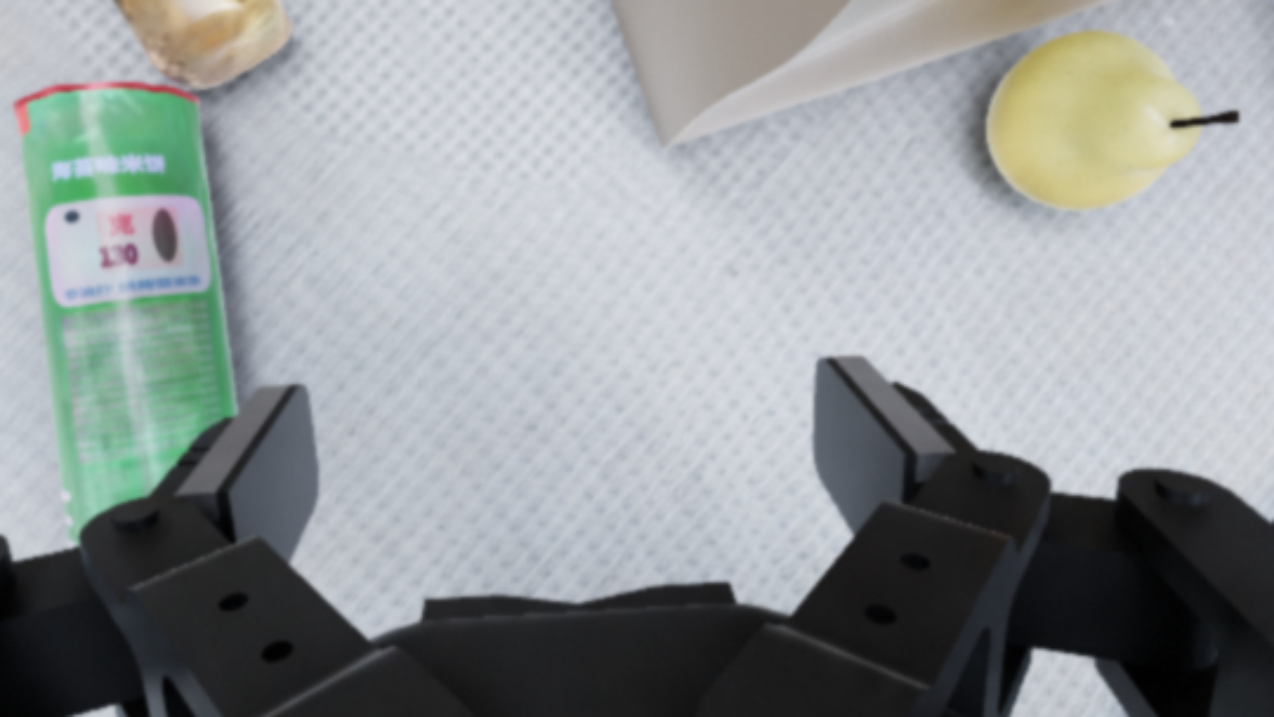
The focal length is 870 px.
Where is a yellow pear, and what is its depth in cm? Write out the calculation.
Position in the image: (1114, 123)
Opposite edges: (1047, 42), (1149, 183)
Span in the image = √((1149 − 1047)² + (183 − 42)²) = 174 px
Physical span ≈ 7.1 cm
Distance from the camera = focal length × physical span ÷ span in the image = 870 × 7.1 ÷ 174 = 35.5 cm
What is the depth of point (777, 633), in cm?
6.8
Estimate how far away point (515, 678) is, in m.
0.08
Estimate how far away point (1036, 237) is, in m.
0.41
